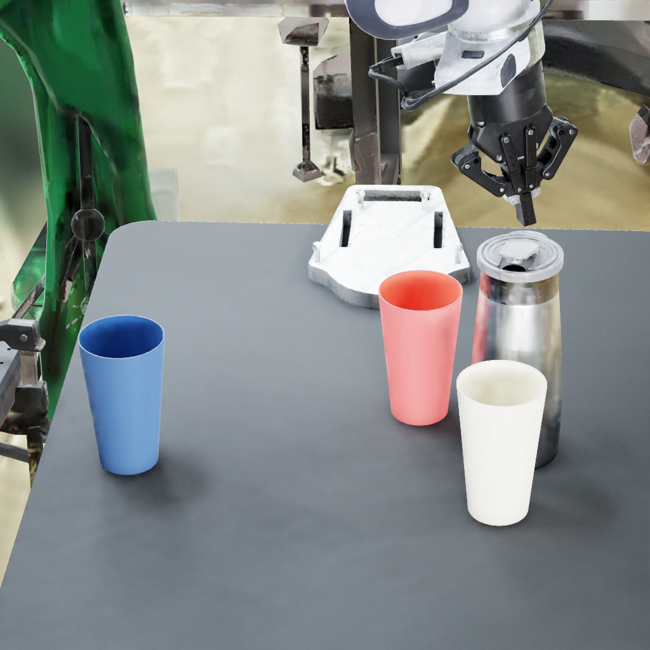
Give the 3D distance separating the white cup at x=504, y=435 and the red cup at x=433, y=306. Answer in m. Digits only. 0.27
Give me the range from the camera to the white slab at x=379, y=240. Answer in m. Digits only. 2.86
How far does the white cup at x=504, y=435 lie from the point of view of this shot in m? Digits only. 2.32
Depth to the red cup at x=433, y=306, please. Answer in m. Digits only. 2.55
